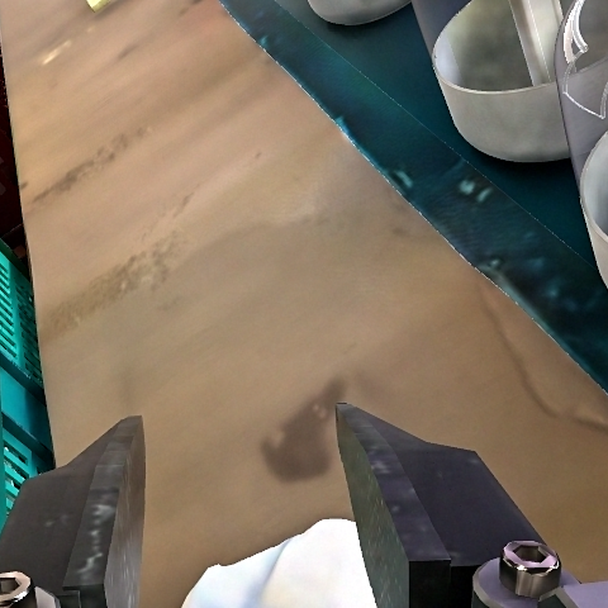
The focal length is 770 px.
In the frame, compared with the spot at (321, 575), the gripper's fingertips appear higher.
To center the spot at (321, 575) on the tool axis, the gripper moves 6.2 centimeters to the right and 20.0 centimeters down.
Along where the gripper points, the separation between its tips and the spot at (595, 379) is 30.7 centimeters.
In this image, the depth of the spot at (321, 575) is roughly 43.2 centimeters.
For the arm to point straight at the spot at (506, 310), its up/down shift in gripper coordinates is 7.9 centimeters down.
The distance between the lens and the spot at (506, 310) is 52.5 centimeters.
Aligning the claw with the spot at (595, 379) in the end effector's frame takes 23.5 centimeters to the right and 10.4 centimeters down.
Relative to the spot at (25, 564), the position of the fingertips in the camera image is higher.
